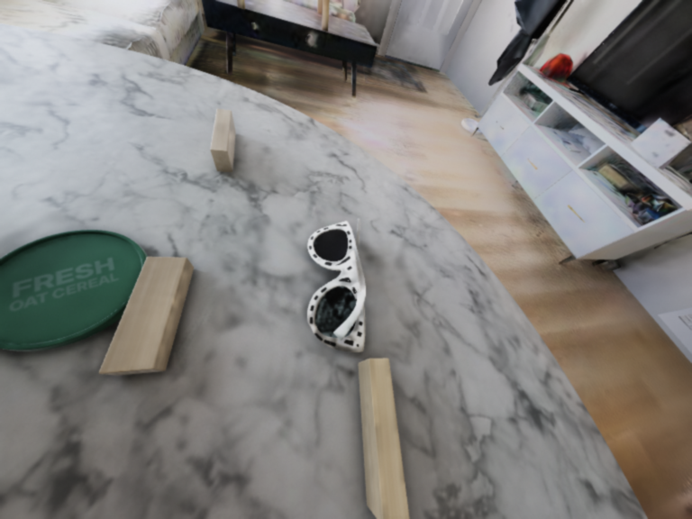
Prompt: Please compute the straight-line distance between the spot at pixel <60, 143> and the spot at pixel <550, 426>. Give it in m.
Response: around 0.497 m

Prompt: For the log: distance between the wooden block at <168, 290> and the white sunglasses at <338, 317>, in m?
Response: around 0.118 m

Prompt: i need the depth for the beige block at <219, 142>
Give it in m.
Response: around 0.214 m

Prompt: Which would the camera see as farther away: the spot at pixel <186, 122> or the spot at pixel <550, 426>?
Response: the spot at pixel <186, 122>

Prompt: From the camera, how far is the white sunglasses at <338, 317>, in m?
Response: around 0.167 m

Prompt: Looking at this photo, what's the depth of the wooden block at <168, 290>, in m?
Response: around 0.143 m

